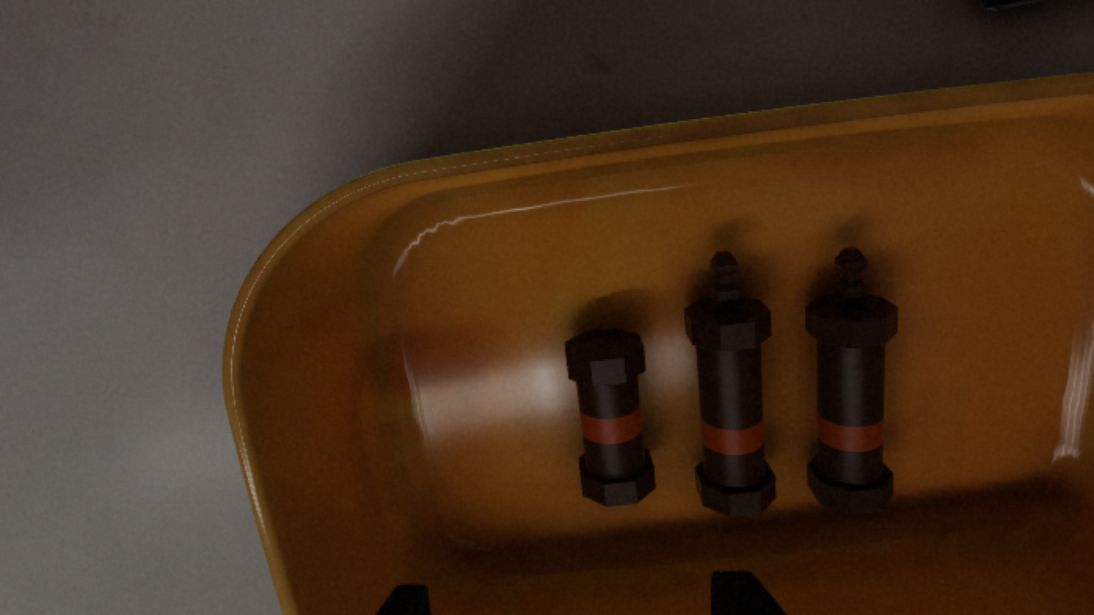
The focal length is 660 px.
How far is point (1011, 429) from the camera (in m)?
0.210
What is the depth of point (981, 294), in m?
0.197
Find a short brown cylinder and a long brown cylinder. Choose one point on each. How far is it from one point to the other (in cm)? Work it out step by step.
Short brown cylinder: pixel (612, 425), depth ≈ 18.7 cm
Long brown cylinder: pixel (849, 383), depth ≈ 18.4 cm
Gap in the image plane ≈ 6.7 cm
Depth gap = 18.7 - 18.4 = 0.3 cm
Total distance = √(gap in the image plane² + depth gap²) = √(6.7² + 0.3²) = 6.7 cm
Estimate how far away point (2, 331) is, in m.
0.203
